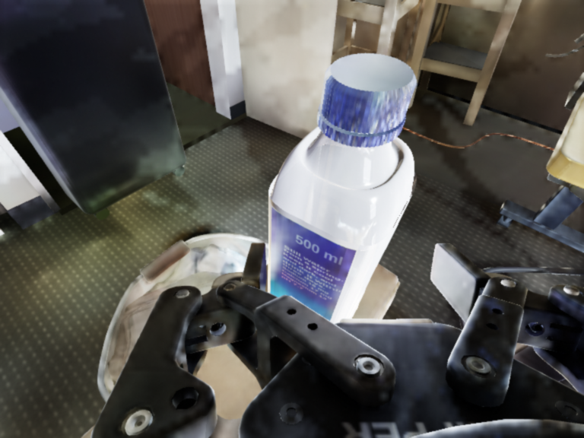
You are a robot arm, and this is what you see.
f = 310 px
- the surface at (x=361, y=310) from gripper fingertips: 0.099 metres
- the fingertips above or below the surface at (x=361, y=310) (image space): above
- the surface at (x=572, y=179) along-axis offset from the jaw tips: 0.174 metres
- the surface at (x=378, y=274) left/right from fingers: 0.049 metres right
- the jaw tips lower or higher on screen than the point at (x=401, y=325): higher
